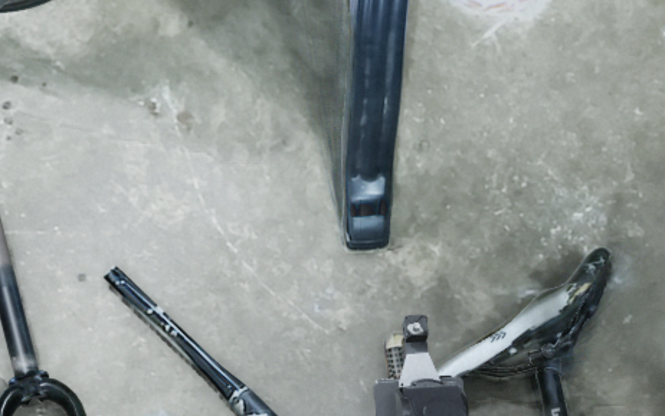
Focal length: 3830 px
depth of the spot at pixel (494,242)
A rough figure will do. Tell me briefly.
4.5 m, roughly.
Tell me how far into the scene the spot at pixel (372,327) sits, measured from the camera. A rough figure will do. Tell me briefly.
Close to 4.5 m.
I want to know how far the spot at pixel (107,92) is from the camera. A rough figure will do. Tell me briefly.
The camera is 4.6 m from the spot at pixel (107,92).
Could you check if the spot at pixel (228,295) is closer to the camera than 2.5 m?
No
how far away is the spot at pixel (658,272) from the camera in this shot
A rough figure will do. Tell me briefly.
Somewhere near 4.6 m.
